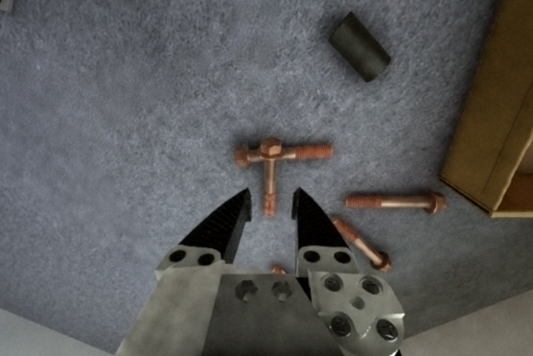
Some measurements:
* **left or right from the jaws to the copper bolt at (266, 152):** left
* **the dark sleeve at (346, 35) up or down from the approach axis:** up
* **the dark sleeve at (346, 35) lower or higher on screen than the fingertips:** higher
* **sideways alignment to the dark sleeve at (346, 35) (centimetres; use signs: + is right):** 3.1
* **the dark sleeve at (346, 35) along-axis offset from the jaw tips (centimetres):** 2.7
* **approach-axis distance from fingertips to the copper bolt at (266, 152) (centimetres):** 1.9
